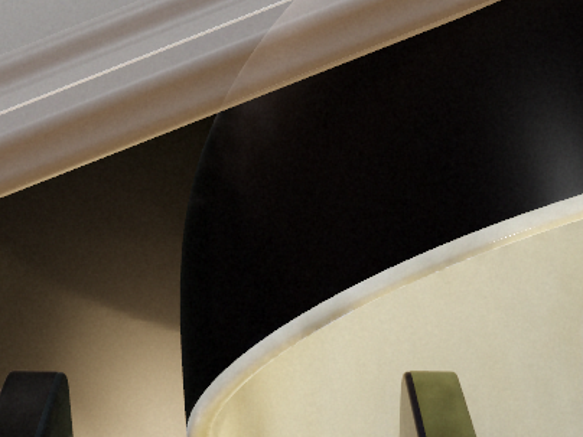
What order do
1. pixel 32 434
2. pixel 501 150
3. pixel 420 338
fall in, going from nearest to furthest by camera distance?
pixel 501 150
pixel 32 434
pixel 420 338

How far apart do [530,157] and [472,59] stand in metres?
0.013

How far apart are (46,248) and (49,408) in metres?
0.074

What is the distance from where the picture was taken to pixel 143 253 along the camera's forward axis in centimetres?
19.9

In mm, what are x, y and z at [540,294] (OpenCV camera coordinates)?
(44, 14, 194)

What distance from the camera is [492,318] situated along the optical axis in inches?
7.61

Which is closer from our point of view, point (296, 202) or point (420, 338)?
point (296, 202)

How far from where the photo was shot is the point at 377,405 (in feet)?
0.601

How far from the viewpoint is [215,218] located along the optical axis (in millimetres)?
123

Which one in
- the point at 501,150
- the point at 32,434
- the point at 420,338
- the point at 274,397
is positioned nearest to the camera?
the point at 501,150

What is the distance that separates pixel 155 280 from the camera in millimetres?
202

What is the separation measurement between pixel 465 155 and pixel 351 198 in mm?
12

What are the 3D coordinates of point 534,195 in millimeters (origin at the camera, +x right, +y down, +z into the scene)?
(21, -2, 94)

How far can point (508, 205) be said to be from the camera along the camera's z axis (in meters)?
0.095

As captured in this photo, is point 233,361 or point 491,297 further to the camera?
point 491,297

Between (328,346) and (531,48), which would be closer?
(531,48)

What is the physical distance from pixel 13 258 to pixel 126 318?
0.079 ft

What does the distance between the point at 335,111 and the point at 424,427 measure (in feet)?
0.124

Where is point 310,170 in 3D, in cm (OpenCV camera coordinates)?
(0.2, -0.5, 10.9)

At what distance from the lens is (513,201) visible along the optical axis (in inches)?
3.73

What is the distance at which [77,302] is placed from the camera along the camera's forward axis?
0.201 metres

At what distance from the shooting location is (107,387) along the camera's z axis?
211 millimetres
